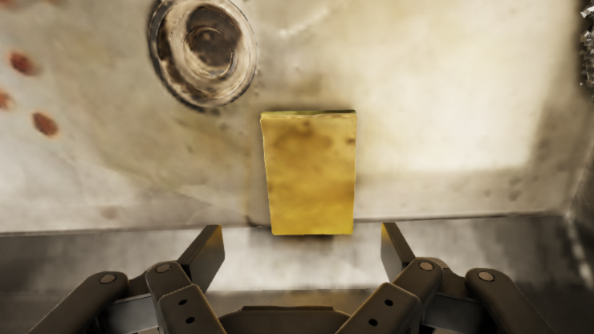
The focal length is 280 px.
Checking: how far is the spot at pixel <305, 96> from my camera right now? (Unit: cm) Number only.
21.5

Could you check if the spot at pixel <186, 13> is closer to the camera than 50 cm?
yes

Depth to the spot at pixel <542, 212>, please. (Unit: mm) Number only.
238

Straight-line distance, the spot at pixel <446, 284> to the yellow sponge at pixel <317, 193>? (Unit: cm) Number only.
13.4

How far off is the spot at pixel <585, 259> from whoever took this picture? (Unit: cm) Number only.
22.0

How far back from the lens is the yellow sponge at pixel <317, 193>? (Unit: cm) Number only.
22.5

